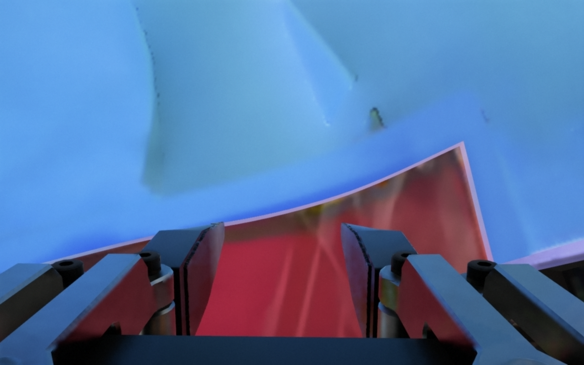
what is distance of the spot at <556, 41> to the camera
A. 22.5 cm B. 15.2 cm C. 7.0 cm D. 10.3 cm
A
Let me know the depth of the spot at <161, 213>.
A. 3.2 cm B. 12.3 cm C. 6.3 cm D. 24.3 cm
D
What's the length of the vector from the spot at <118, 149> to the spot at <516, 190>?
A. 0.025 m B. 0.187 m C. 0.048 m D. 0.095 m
B
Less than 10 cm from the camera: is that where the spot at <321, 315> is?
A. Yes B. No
B
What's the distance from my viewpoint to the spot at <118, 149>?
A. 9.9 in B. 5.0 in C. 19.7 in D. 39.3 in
A
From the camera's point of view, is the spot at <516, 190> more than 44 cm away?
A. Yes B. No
B
